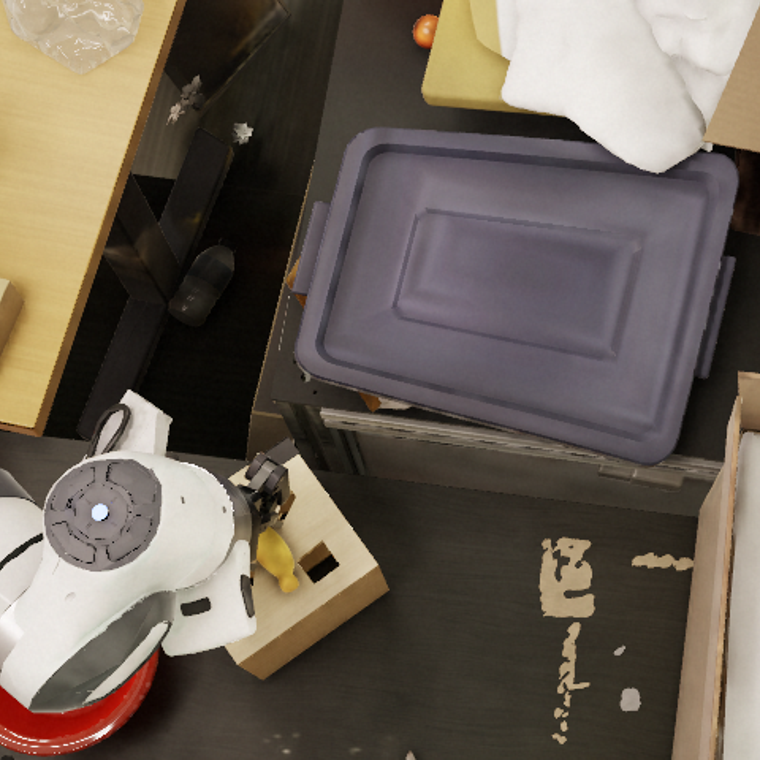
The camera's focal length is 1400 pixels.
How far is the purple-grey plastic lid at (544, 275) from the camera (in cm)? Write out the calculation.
Actual size: about 38.9 cm
Edge pixels: (312, 215), (721, 321)
Size in the image = sqrt((721 - 312)^2 + (321 - 215)^2) = 423 px
Distance from the camera = focal length * actual size / size in the image = 1400 * 38.9 / 423 = 128.7 cm
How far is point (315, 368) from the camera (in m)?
1.24
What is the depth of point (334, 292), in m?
1.25
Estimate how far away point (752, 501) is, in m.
1.09
